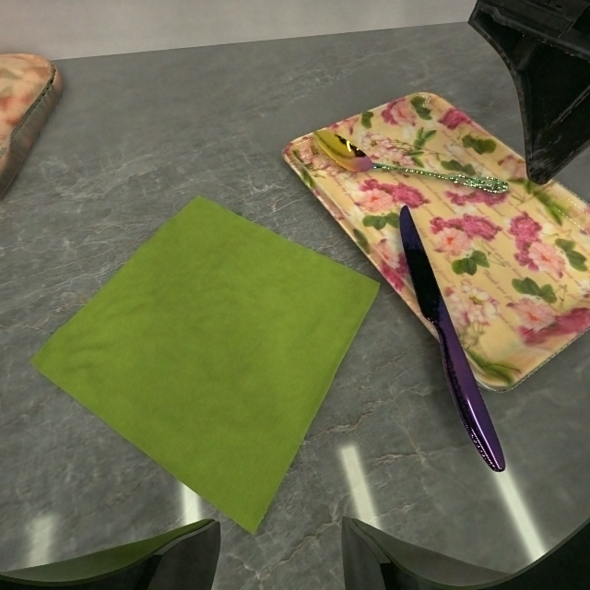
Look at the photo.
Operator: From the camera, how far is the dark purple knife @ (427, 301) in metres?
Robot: ~0.232 m
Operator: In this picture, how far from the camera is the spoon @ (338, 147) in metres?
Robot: ~0.317 m
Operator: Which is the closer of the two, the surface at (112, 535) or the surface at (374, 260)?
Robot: the surface at (112, 535)
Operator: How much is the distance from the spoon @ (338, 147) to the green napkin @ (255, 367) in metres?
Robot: ~0.242 m
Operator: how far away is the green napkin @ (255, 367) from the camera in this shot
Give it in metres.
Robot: ~0.225 m
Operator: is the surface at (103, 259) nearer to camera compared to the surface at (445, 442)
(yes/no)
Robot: no
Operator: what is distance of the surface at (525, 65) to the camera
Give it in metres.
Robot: ~0.171 m
